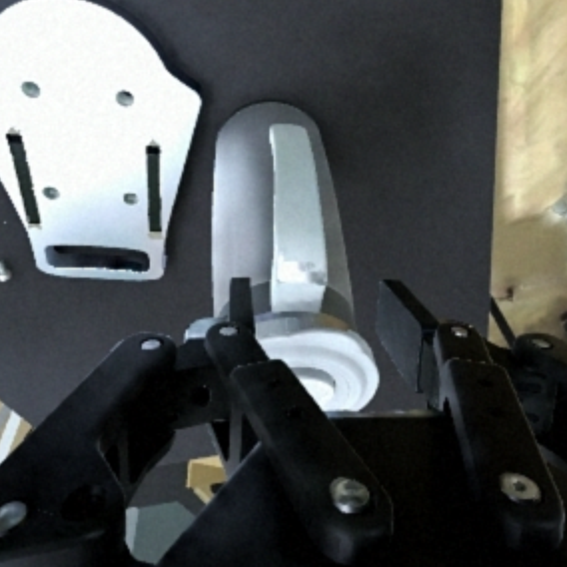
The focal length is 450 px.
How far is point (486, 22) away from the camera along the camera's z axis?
0.323 meters

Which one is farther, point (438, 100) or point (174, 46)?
point (438, 100)

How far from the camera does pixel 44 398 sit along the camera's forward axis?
683 mm

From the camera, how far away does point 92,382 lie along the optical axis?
0.097 metres

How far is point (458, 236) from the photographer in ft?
1.626

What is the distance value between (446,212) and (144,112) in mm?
314

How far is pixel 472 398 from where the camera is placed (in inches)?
3.70

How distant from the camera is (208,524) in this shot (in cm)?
7.4

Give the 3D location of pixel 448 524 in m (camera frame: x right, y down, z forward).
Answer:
(0.024, 0.034, 0.077)

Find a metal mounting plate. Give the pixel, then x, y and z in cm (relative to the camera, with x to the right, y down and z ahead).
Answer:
(56, 144), at (-18.9, -11.7, 35.0)

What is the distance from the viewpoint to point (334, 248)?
26.5 centimetres

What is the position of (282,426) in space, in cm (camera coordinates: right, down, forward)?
(-0.1, 2.3, 8.4)

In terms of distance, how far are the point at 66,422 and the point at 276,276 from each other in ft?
0.425

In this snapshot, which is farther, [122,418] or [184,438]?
[184,438]

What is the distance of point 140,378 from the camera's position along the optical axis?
10.1cm

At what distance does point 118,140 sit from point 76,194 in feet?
0.240

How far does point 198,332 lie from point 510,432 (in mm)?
78
